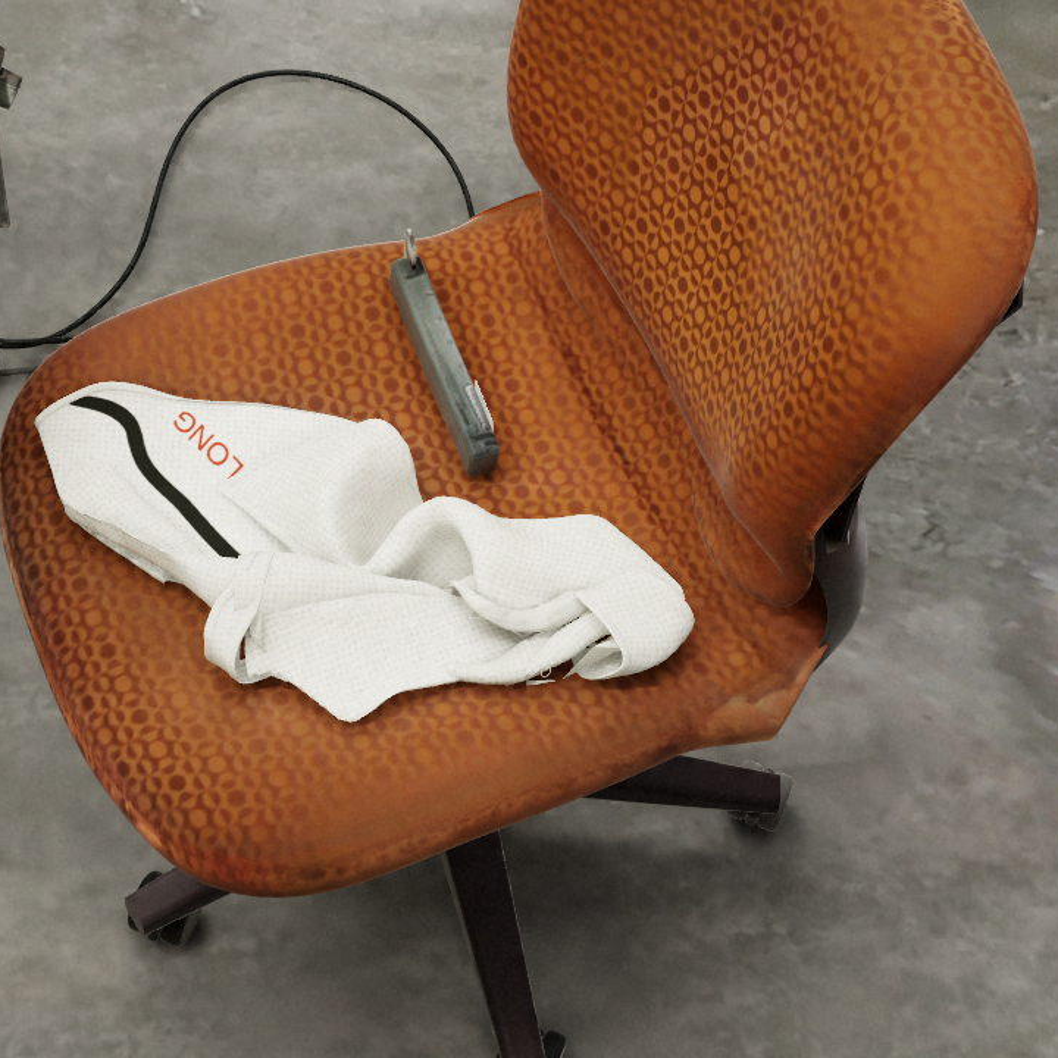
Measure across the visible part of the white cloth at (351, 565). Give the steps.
Actual size ≈ 45.9 cm
Endpoints: (45, 453), (639, 671)
Apparent size = √((639 − 45)² + (671 − 453)²) = 633 px
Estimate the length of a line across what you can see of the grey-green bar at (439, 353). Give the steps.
Actual size ≈ 18.2 cm
Endpoints: (399, 258), (490, 471)
Apparent size = √((490 − 399)² + (471 − 258)²) = 232 px
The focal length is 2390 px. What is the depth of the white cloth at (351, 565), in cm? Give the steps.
Depth = focal length × actual size ÷ apparent size = 2390 × 45.9 ÷ 633 = 173.3 cm
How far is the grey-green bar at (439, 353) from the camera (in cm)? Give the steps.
Depth = focal length × actual size ÷ apparent size = 2390 × 18.2 ÷ 232 = 187.5 cm
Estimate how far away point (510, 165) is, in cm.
263.9
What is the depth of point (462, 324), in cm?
186.2
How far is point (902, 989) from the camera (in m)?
2.129
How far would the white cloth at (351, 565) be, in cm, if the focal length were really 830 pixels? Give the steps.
Depth = focal length × actual size ÷ apparent size = 830 × 45.9 ÷ 633 = 60.2 cm
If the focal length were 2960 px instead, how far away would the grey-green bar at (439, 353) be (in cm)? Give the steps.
Depth = focal length × actual size ÷ apparent size = 2960 × 18.2 ÷ 232 = 232.2 cm
